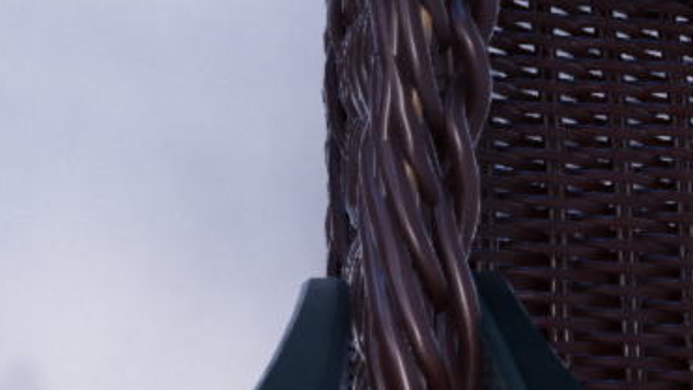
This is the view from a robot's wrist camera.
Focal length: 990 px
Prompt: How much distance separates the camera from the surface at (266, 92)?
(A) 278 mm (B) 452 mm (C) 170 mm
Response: (A)

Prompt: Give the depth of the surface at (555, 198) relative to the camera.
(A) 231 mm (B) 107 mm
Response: (A)

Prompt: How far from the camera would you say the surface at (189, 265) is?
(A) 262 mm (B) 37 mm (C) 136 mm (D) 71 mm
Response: (A)

